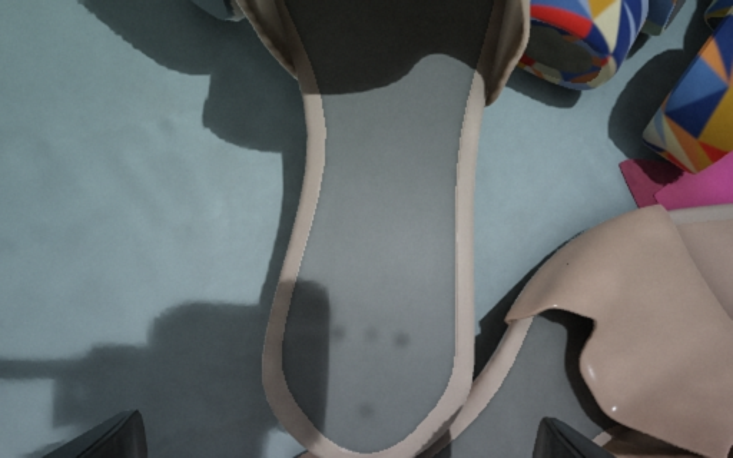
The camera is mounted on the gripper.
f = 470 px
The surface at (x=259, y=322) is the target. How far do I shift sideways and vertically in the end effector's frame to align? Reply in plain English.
The in-plane displacement from the gripper axis to the surface at (x=259, y=322) amounts to 0.033 m to the left and 0.024 m down.
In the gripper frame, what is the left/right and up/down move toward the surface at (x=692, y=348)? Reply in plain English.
The in-plane displacement from the gripper axis to the surface at (x=692, y=348) amounts to 0.140 m to the right and 0.039 m down.
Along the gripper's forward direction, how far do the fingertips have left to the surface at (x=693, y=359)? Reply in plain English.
Looking down the gripper's axis, the fingertips are behind the surface at (x=693, y=359) by 0.082 m.
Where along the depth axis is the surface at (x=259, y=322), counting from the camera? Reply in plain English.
The surface at (x=259, y=322) is at a depth of 0.179 m.
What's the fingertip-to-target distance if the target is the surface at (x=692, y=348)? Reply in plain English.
The gap from the gripper tips to the surface at (x=692, y=348) is around 0.168 m.
